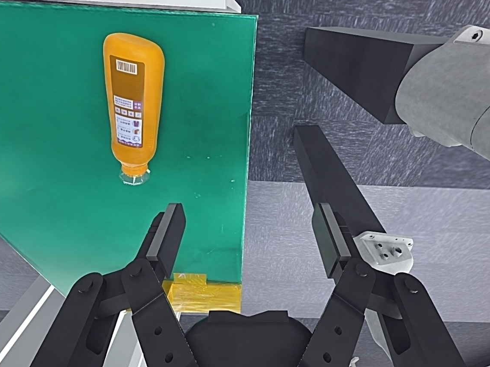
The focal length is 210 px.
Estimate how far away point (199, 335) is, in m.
0.075
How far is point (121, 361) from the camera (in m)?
0.875
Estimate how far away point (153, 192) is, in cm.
55.7
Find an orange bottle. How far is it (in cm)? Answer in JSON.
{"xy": [138, 93], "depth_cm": 33.7}
